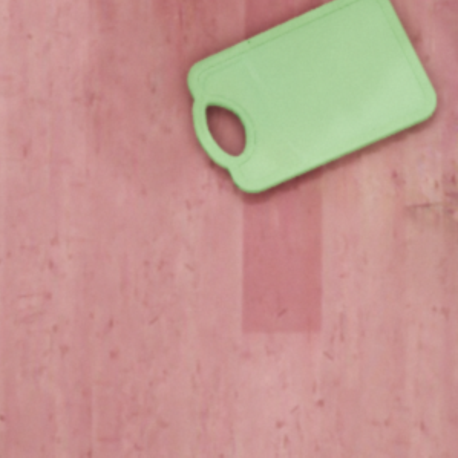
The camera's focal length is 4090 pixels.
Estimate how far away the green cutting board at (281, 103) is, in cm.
245.8
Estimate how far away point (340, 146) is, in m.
2.430
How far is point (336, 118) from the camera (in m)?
2.436
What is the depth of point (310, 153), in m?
2.429
